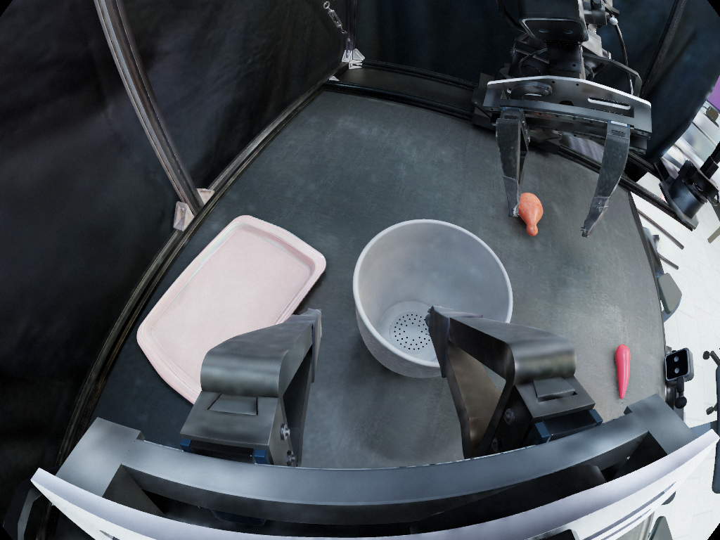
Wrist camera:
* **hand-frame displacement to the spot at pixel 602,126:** Right 210 mm, up 124 mm, forward 96 mm.
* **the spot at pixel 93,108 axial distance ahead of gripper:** 128 mm.
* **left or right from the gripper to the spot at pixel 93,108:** Left.
